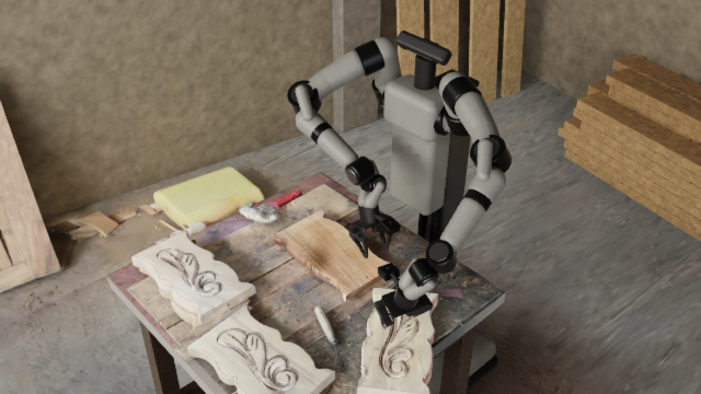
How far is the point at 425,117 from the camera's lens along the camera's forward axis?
201.8cm

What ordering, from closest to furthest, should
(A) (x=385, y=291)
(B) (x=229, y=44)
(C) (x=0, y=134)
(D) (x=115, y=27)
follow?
1. (A) (x=385, y=291)
2. (C) (x=0, y=134)
3. (D) (x=115, y=27)
4. (B) (x=229, y=44)

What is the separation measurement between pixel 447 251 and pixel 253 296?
0.632 meters

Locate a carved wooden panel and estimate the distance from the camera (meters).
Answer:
(280, 367), 1.785 meters

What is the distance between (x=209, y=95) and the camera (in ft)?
12.303

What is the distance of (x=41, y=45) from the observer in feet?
10.349

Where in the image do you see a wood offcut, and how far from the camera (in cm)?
(81,236), 346.3 cm

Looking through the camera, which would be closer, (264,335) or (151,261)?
(264,335)

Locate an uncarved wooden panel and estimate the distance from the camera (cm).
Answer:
(314, 243), 216.2 cm

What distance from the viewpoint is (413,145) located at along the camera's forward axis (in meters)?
2.148

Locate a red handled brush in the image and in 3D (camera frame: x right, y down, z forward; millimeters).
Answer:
(251, 212), at (-308, 49, 2279)

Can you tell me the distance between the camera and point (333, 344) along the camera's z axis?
186.9 cm

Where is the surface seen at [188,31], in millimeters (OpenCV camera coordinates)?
(-772, -793, 3503)

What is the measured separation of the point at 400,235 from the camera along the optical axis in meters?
2.250

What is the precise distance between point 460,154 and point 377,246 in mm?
393

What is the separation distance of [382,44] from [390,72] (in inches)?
3.56

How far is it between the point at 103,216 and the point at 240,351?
200.6cm

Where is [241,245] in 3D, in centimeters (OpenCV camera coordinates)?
(-32.7, 14.6, 219.8)

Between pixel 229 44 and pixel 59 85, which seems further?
pixel 229 44

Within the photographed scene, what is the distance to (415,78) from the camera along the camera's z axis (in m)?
2.049

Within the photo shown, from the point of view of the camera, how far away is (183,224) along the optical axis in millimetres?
3501

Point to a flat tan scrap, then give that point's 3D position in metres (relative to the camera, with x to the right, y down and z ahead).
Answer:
[94,218], at (-1.244, 0.104, 3.562)
